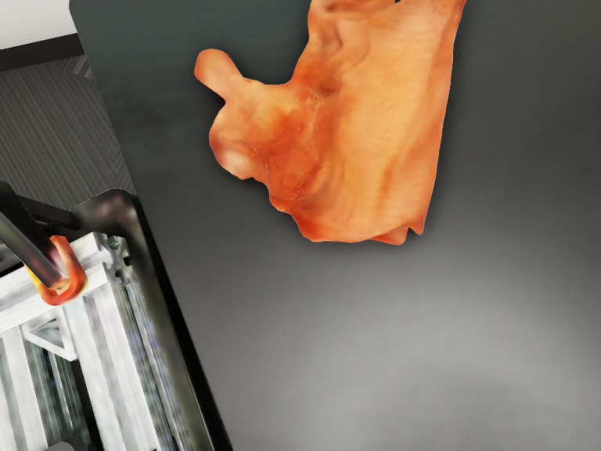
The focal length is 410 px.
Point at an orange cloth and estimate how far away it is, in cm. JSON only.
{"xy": [361, 172], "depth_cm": 23.0}
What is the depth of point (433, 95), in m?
0.230
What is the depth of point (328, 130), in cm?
24.9
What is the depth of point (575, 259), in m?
0.227
